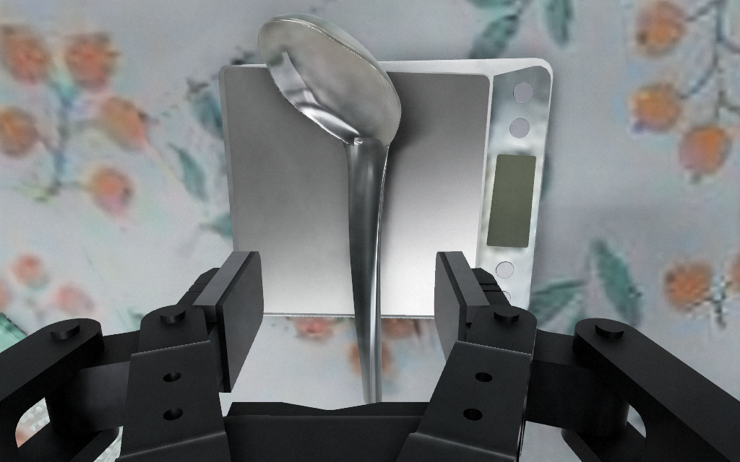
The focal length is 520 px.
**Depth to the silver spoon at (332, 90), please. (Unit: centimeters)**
17.5 centimeters

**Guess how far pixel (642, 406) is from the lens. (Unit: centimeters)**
8.2 centimeters

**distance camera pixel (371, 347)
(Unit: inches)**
8.3 inches

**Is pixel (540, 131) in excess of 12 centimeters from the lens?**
yes

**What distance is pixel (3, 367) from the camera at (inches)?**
3.4 inches

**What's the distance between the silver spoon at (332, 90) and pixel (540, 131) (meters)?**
0.081 meters

